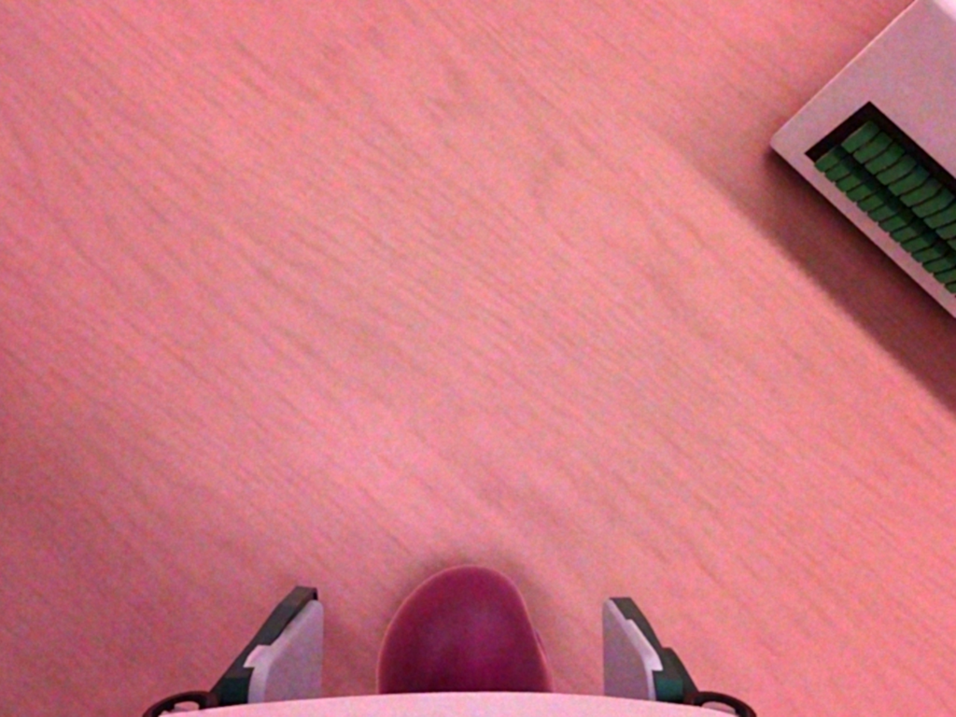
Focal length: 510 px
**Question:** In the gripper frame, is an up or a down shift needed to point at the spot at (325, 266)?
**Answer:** up

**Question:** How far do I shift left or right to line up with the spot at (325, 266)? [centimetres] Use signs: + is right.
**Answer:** -5.3

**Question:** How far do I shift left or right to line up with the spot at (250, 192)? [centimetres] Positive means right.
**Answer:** -8.4

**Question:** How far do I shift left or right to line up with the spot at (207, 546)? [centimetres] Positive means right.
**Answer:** -9.3

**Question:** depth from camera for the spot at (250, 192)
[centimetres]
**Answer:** 19.7

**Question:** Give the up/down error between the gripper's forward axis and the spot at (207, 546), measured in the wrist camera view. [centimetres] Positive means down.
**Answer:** -1.9

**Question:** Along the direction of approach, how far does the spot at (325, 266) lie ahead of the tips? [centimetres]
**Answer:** 3.7

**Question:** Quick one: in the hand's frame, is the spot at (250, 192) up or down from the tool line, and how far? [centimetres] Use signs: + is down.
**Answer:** -15.2

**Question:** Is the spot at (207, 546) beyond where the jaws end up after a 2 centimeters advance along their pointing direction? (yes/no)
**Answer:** yes

